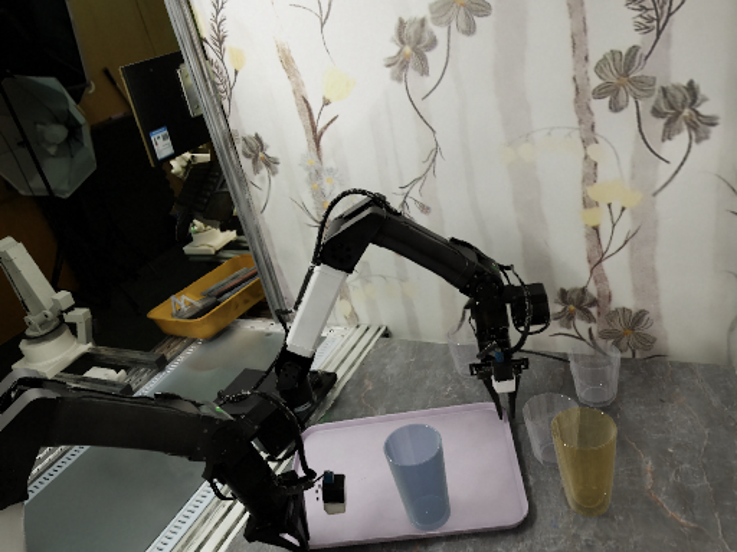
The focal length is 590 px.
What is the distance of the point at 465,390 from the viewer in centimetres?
113.7

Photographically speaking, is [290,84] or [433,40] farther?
[290,84]

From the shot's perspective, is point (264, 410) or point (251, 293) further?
point (251, 293)

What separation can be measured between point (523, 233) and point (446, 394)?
13.58 inches

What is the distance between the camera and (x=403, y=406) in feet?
3.724

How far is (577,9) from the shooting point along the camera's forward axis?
916mm

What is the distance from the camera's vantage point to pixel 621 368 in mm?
1096

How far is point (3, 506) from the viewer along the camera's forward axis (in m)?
0.580

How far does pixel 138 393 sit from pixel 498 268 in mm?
881

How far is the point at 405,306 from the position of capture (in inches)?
53.30

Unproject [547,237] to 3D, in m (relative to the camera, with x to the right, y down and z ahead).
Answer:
(0.342, -0.073, 1.123)

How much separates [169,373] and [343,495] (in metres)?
0.760

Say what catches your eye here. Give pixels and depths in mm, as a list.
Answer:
- yellow glass [590,496]: 807 mm
- blue glass [432,508]: 842 mm
- clear glass [590,387]: 998 mm
- yellow tub [202,324]: 1476 mm

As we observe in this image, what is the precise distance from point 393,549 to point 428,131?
2.392 feet

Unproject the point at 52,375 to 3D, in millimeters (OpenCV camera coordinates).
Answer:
(-790, 250, 1474)

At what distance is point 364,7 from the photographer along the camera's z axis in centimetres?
105.6

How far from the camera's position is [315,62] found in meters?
1.151

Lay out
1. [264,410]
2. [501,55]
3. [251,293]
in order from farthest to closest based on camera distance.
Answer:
[251,293] > [501,55] > [264,410]
